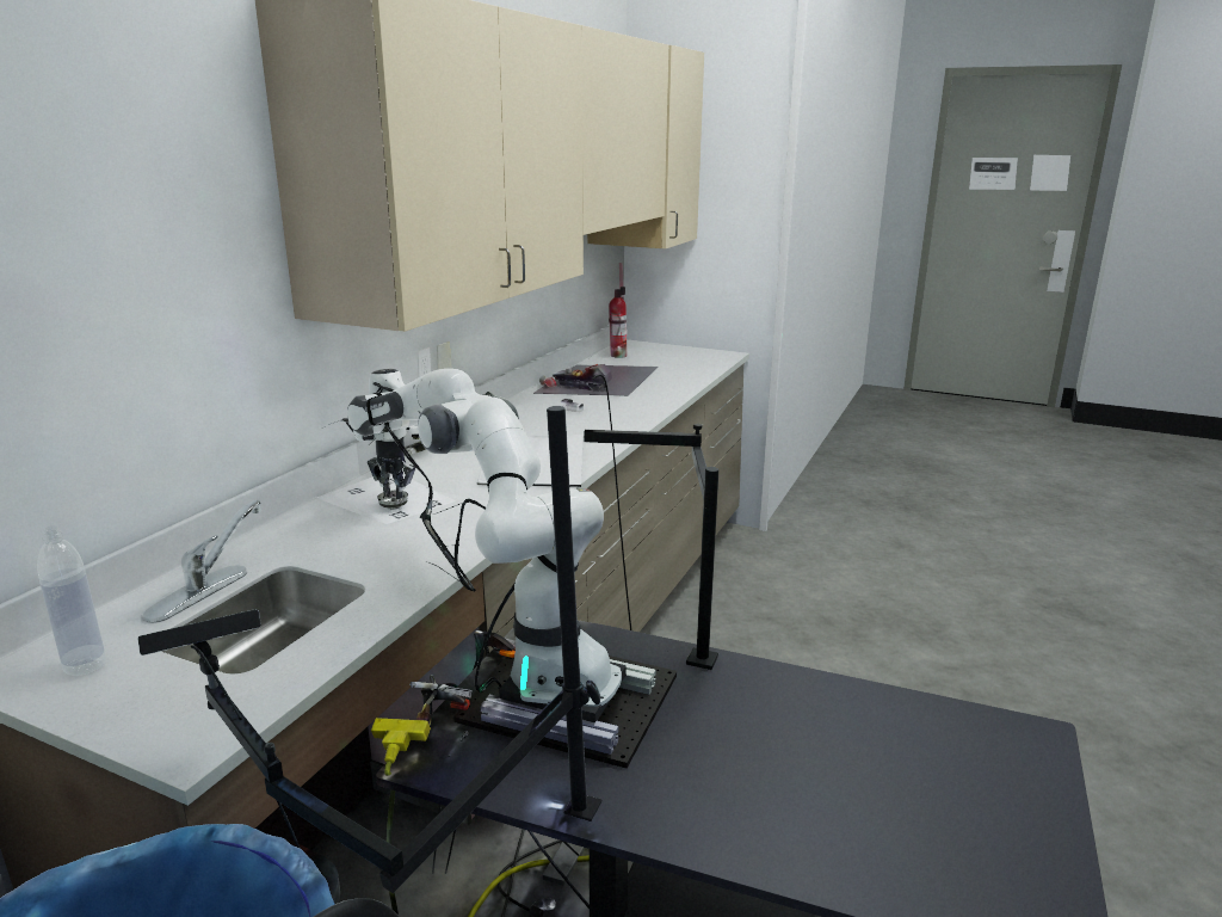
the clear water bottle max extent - 0.3 meters.
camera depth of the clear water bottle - 1.6 meters.
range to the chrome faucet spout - 1.9 meters.
